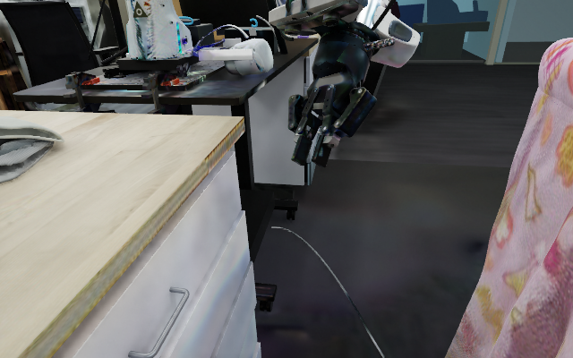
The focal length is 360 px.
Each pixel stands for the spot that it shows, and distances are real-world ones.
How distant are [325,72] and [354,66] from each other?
4.1cm

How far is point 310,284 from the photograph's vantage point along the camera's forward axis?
1529mm

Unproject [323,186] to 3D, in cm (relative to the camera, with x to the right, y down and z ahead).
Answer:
(24.1, 4.9, 231.7)

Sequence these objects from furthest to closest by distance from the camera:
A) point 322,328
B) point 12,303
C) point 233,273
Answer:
1. point 322,328
2. point 233,273
3. point 12,303

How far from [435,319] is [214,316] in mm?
1033

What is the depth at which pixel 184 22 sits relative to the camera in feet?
4.27

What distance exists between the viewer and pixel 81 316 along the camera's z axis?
1.008 feet

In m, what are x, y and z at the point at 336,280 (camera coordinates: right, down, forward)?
(0.215, 0.439, 1.545)

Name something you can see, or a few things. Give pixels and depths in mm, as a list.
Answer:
- drawer (225, 280): 685 mm

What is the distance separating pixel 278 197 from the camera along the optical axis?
2179 millimetres

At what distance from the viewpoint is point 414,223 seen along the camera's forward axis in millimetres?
1917

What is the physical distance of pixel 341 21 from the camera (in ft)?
1.45

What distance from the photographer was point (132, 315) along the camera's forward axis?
39.6 centimetres

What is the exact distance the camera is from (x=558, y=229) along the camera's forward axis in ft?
1.37

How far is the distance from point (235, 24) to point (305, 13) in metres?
1.28

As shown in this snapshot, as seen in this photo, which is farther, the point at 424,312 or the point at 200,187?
the point at 424,312

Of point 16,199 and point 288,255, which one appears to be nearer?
point 16,199

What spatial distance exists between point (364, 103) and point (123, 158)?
37.9 centimetres
